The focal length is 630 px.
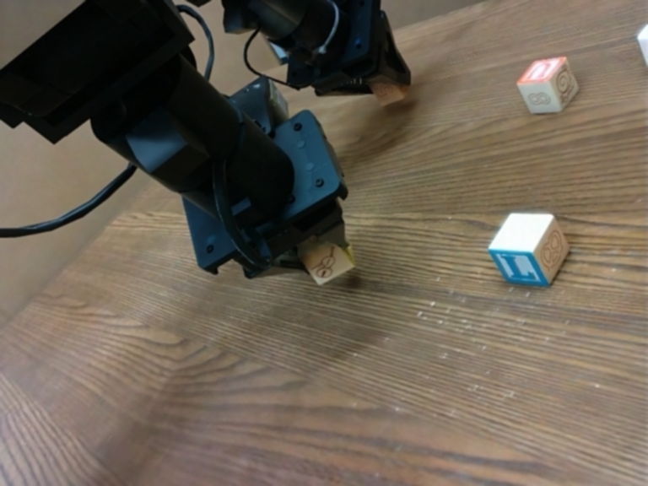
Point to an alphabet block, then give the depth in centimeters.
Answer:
[542,83], 48.4 centimeters

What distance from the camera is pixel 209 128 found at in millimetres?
307

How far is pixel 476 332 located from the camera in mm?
372

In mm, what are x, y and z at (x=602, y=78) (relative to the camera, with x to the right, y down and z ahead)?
(219, -130, 497)

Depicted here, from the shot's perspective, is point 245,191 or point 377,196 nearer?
point 245,191

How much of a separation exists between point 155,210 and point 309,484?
0.618 meters

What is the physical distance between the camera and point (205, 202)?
1.119 feet

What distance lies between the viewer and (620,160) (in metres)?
0.413

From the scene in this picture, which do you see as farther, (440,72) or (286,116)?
(440,72)

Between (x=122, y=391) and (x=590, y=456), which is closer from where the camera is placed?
(x=590, y=456)

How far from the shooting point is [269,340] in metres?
0.491

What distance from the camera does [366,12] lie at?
1.832 ft

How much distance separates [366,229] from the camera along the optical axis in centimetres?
53.1

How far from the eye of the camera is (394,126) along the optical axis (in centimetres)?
65.1

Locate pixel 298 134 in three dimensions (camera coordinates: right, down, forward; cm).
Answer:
(-1.6, -6.6, 38.4)

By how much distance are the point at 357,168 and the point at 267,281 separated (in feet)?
0.499

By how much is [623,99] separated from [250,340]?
33.6 cm

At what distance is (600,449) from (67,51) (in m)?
0.277
